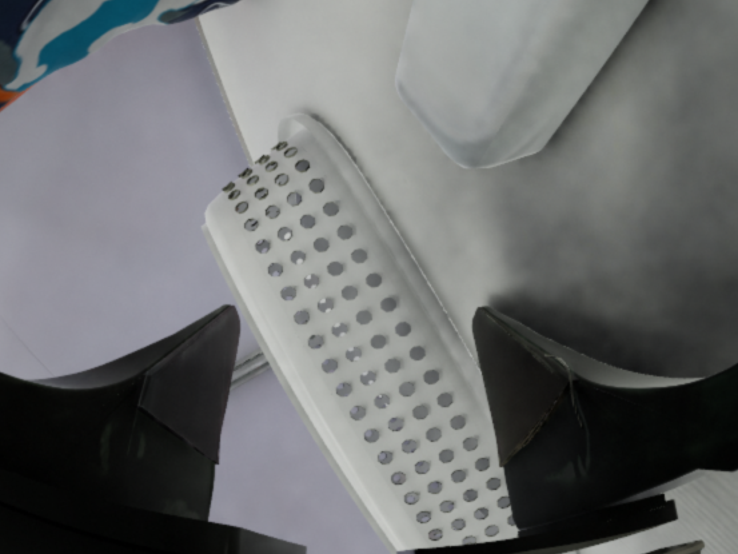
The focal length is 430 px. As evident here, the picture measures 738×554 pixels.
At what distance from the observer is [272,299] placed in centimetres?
21.3

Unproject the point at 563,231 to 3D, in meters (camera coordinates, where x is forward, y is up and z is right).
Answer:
(0.099, 0.011, 0.049)

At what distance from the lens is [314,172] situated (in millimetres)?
214

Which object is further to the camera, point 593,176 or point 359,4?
point 359,4

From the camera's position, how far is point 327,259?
21.1 cm

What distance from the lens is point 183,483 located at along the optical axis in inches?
3.88

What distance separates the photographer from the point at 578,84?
0.208 ft

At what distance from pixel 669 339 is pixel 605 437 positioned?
0.031 meters

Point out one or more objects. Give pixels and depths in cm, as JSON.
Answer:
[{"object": "white plastic basket", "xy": [295, 343], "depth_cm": 21.1}]

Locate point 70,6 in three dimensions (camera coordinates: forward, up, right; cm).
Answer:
(11.6, 10.8, -12.1)

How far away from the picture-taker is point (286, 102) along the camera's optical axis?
25.9cm

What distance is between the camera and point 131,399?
0.253 feet

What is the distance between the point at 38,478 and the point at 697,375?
128 millimetres

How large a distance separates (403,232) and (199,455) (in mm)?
130

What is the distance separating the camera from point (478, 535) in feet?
0.657

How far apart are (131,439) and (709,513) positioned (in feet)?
0.506

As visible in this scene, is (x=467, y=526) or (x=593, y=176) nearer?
(x=593, y=176)

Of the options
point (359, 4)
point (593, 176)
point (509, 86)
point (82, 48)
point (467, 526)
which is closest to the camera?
point (509, 86)
